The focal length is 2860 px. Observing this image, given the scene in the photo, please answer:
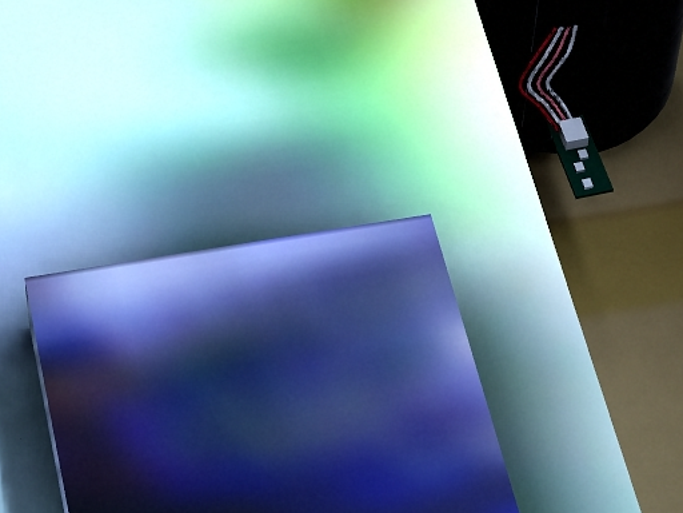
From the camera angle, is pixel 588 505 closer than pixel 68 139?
Yes

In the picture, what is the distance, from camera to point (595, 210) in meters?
1.04

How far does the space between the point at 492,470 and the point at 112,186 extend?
101 mm

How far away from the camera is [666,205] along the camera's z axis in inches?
41.06

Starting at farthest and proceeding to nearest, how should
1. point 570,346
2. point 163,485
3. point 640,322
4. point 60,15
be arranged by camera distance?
point 640,322 > point 60,15 > point 570,346 > point 163,485

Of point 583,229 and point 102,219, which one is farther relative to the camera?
point 583,229

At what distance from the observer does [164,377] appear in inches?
19.75

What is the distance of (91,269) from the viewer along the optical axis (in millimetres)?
515

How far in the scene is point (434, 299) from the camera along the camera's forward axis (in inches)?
20.21

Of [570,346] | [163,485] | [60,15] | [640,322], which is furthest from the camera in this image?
[640,322]

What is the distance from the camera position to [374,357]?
0.51 meters

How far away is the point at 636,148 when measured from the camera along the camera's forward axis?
1058 mm

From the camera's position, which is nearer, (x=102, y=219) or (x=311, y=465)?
(x=311, y=465)

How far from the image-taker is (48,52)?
1.852ft

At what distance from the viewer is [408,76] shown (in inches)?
22.18

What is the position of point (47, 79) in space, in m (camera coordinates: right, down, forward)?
(-0.058, -0.035, 0.560)

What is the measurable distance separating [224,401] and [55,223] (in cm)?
6.1

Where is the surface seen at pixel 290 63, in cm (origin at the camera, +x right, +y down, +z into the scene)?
(-1.0, -3.8, 56.5)

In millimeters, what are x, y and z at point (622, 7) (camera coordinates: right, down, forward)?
(97, -86, 988)

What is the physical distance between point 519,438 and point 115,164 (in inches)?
3.81

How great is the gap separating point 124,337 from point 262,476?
3.8 cm

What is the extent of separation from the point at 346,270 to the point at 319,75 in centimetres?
6.0

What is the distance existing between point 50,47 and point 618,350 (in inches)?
18.55
